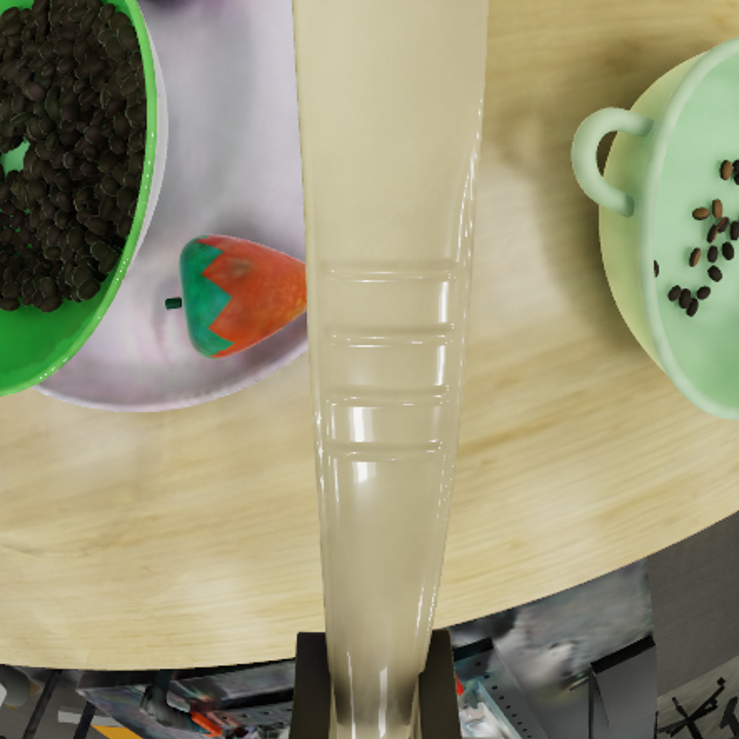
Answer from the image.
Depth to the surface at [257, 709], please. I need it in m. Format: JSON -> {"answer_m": 0.352}
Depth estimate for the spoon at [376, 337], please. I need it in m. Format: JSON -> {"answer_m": 0.058}
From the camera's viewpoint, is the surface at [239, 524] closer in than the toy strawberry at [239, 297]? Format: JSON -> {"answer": false}
